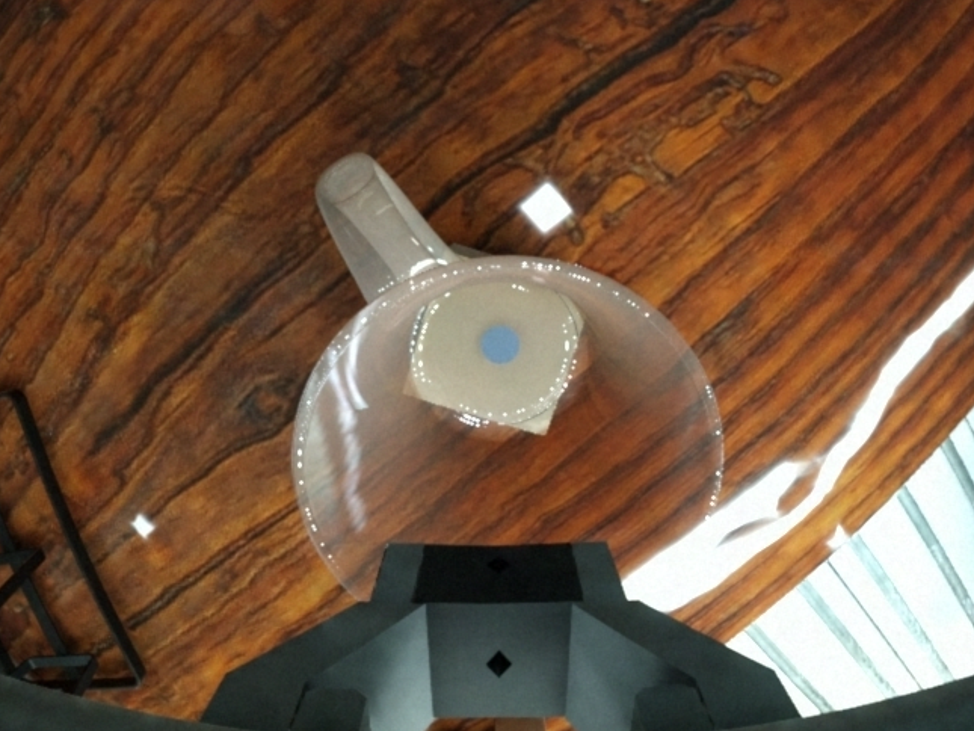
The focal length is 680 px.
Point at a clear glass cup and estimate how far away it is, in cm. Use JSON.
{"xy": [476, 441], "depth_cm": 25.2}
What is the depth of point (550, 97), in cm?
30.6
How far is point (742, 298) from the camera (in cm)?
32.2
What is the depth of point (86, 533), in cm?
33.6
